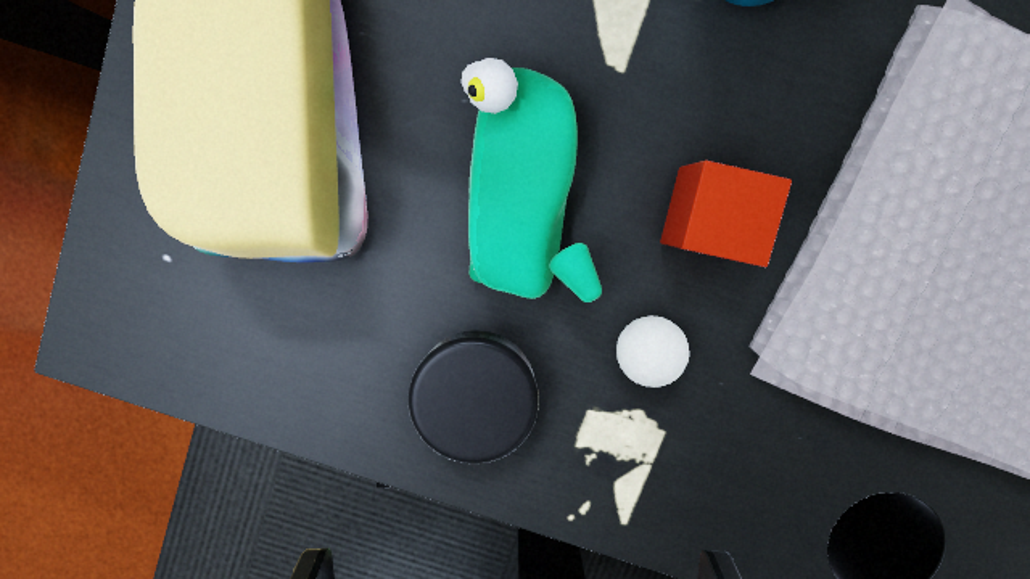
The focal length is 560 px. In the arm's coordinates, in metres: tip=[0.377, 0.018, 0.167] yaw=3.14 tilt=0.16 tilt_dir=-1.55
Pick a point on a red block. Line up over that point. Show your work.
Red block: pixel (697, 217)
Going straight down, the gripper lands at: (517, 372)
Error right in the picture ≈ 0.088 m
Error up in the picture ≈ 0.081 m
Picture right, in the arm's axes = (cos(yaw), sin(yaw)) = (cos(3.14), sin(3.14)) = (-1.000, 0.002)
Picture up, in the arm's axes = (-sin(yaw), cos(yaw)) = (-0.002, -1.000)
Move = error right × picture right + error up × picture up = 0.088 × (-1.000, 0.002) + 0.081 × (-0.002, -1.000) = (-0.088, -0.081) m
Goal = tip + move = (0.377, 0.018) + (-0.088, -0.081) = (0.289, -0.063) m
Distance to move = √((-0.088)² + (-0.081)²) = 0.120 m
Already lined up (within 0.02 m)? 0.120 ≥ 0.02, so no
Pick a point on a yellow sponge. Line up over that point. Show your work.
Yellow sponge: pixel (243, 134)
Going straight down, the gripper lands at: (517, 372)
Error right in the picture ≈ -0.115 m
Error up in the picture ≈ 0.118 m
Picture right, in the arm's axes = (cos(yaw), sin(yaw)) = (cos(3.14), sin(3.14)) = (-1.000, 0.002)
Picture up, in the arm's axes = (-sin(yaw), cos(yaw)) = (-0.002, -1.000)
Move = error right × picture right + error up × picture up = -0.115 × (-1.000, 0.002) + 0.118 × (-0.002, -1.000) = (0.115, -0.118) m
Goal = tip + move = (0.377, 0.018) + (0.115, -0.118) = (0.492, -0.100) m
Distance to move = √(0.115² + (-0.118)²) = 0.165 m
Already lined up (within 0.02 m)? 0.165 ≥ 0.02, so no
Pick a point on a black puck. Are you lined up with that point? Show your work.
Black puck: pixel (464, 380)
Going straight down, the gripper lands at: (517, 372)
Error right in the picture ≈ -0.028 m
Error up in the picture ≈ -0.005 m
Picture right, in the arm's axes = (cos(yaw), sin(yaw)) = (cos(3.14), sin(3.14)) = (-1.000, 0.002)
Picture up, in the arm's axes = (-sin(yaw), cos(yaw)) = (-0.002, -1.000)
Move = error right × picture right + error up × picture up = -0.028 × (-1.000, 0.002) + (-0.005) × (-0.002, -1.000) = (0.028, 0.005) m
Goal = tip + move = (0.377, 0.018) + (0.028, 0.005) = (0.405, 0.023) m
Distance to move = √(0.028² + 0.005²) = 0.028 m
Lined up (within 0.02 m)? 0.028 ≥ 0.02, so no
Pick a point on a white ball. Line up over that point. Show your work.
White ball: pixel (663, 359)
Going straight down, the gripper lands at: (517, 372)
Error right in the picture ≈ 0.076 m
Error up in the picture ≈ 0.009 m
Picture right, in the arm's axes = (cos(yaw), sin(yaw)) = (cos(3.14), sin(3.14)) = (-1.000, 0.002)
Picture up, in the arm's axes = (-sin(yaw), cos(yaw)) = (-0.002, -1.000)
Move = error right × picture right + error up × picture up = 0.076 × (-1.000, 0.002) + 0.009 × (-0.002, -1.000) = (-0.076, -0.009) m
Goal = tip + move = (0.377, 0.018) + (-0.076, -0.009) = (0.301, 0.009) m
Distance to move = √((-0.076)² + (-0.009)²) = 0.077 m
Already lined up (within 0.02 m)? 0.077 ≥ 0.02, so no
